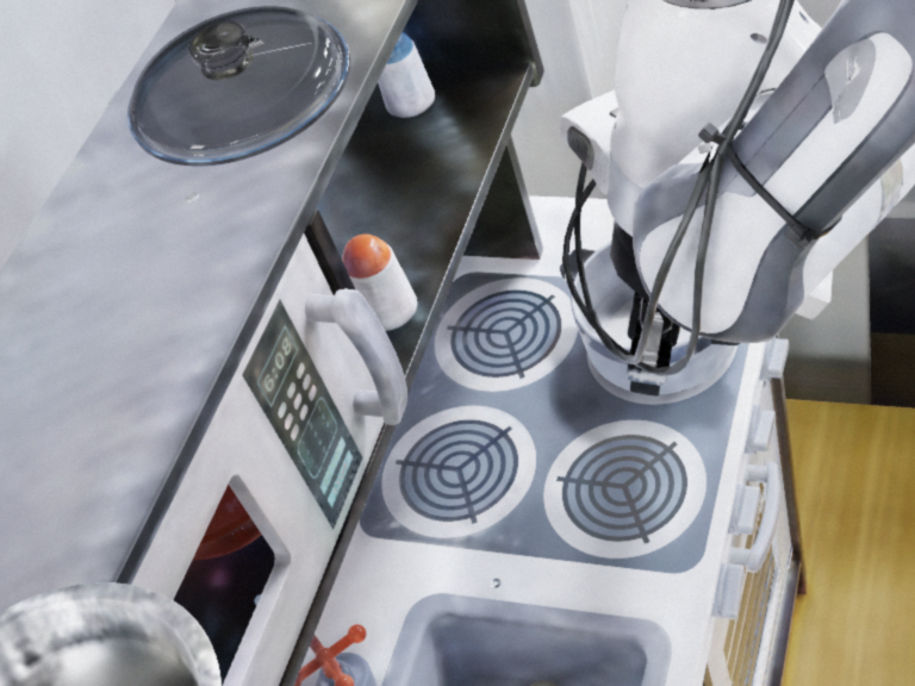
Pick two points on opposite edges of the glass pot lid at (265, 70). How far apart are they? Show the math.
Physical span ≈ 12.2 cm
Edges: (133, 137), (340, 33)
Span in pixels = sqrt((340 - 133)^2 + (137 - 33)^2) = 232 px
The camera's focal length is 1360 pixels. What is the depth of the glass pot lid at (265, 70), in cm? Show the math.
Distance from the camera = focal length * physical span / span in pixels = 1360 * 12.2 / 232 = 71.5 cm
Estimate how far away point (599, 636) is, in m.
0.901
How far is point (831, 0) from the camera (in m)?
1.308
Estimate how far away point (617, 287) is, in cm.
107.8
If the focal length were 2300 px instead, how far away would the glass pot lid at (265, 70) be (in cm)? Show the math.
Distance from the camera = focal length * physical span / span in pixels = 2300 * 12.2 / 232 = 120.9 cm
